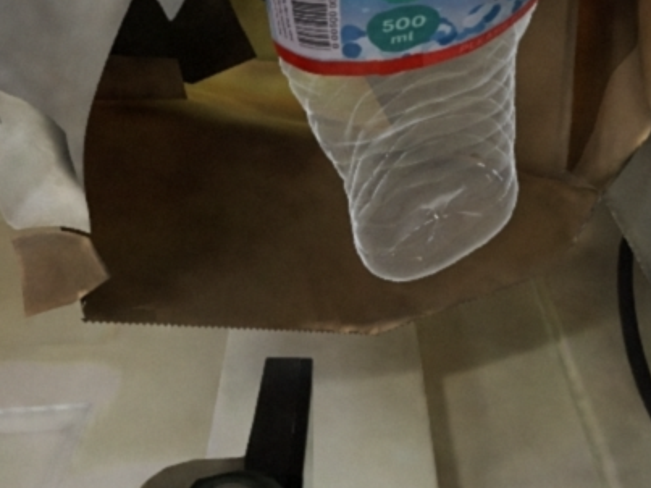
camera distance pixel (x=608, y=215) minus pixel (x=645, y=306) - 10.6 centimeters
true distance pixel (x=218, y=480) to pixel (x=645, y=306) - 46.1 centimeters
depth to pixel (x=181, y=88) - 41.3 centimeters
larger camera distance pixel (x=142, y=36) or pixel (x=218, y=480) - Pixel (x=142, y=36)
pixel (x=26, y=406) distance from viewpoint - 73.0 centimeters
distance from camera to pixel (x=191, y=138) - 40.5 centimeters
